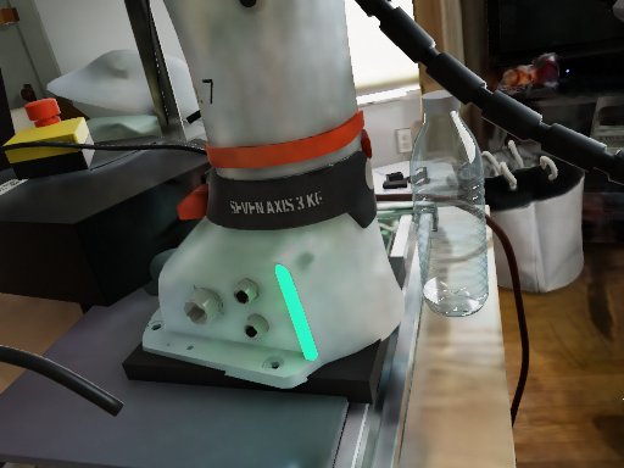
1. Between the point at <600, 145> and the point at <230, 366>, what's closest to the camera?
point at <600, 145>
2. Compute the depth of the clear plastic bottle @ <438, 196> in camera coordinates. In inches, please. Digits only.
16.7
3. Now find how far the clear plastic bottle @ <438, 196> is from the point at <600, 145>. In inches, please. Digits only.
10.1
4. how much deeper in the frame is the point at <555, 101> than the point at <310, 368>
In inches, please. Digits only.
60.6
